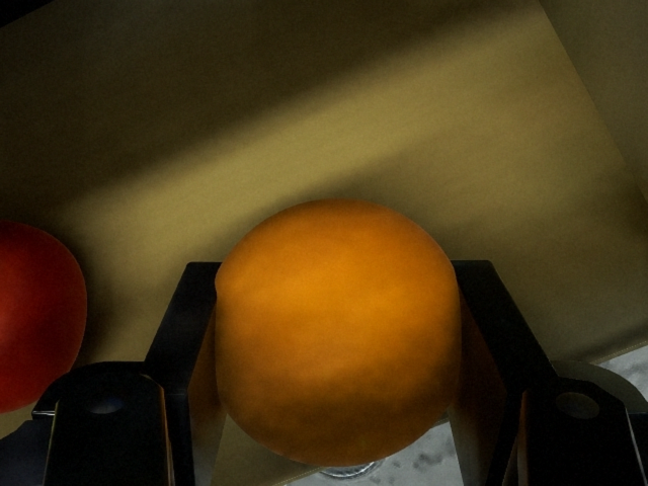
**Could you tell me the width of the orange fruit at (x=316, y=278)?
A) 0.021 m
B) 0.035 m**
B

